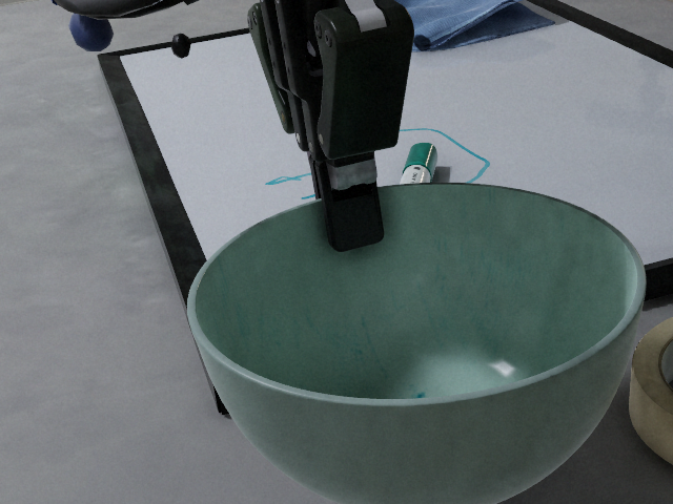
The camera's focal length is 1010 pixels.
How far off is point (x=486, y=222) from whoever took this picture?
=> 397 mm
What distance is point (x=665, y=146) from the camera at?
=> 652 mm
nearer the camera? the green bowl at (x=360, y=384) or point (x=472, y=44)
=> The green bowl at (x=360, y=384)
